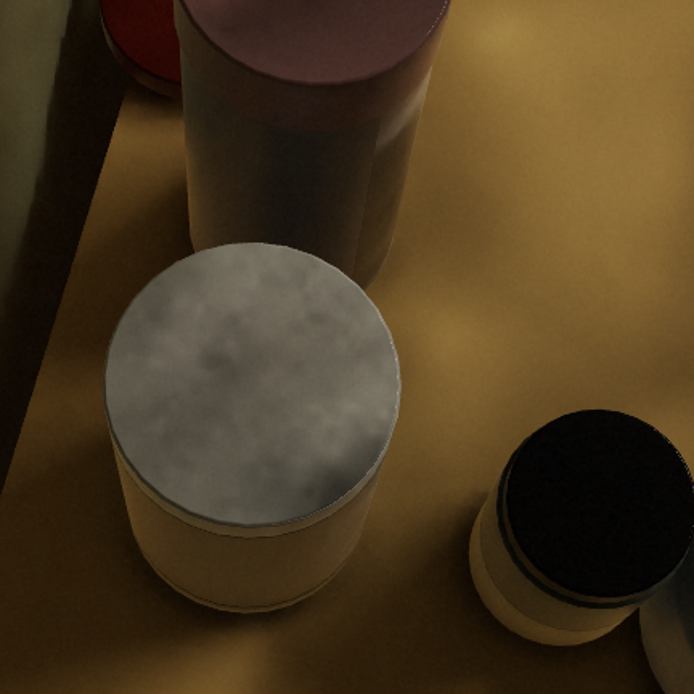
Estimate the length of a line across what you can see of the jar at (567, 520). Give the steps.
Physical size ≈ 6.1 cm
Endpoints: (496, 480), (671, 578)
Size in pixels = √((671 - 496)² + (578 - 480)²) = 201 px
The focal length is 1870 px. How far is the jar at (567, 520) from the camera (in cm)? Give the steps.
Depth = focal length × physical size / size in pixels = 1870 × 6.1 / 201 = 56.8 cm
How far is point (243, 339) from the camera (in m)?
0.528
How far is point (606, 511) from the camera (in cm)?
57.3
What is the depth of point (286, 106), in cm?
50.5
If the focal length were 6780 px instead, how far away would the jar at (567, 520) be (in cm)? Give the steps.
Depth = focal length × physical size / size in pixels = 6780 × 6.1 / 201 = 205.8 cm
